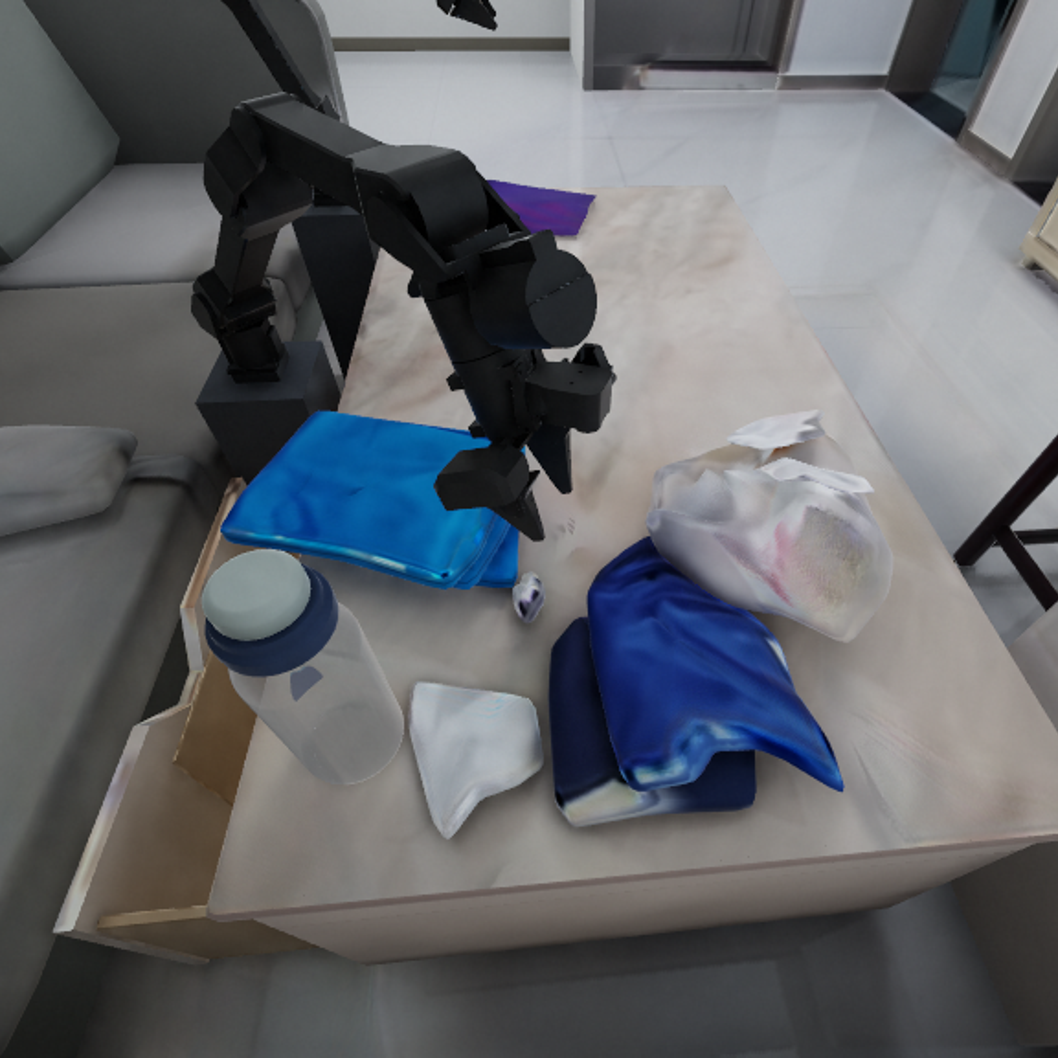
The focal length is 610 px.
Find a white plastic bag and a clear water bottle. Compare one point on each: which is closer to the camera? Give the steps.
White plastic bag: pixel (772, 540), depth ≈ 53.0 cm
Clear water bottle: pixel (337, 717), depth ≈ 41.3 cm
Comparison: 41.3 < 53.0
Answer: clear water bottle
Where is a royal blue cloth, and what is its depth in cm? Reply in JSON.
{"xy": [695, 667], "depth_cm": 49.3}
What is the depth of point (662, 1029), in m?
0.745
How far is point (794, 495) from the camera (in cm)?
54.6
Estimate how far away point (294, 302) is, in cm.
131.7
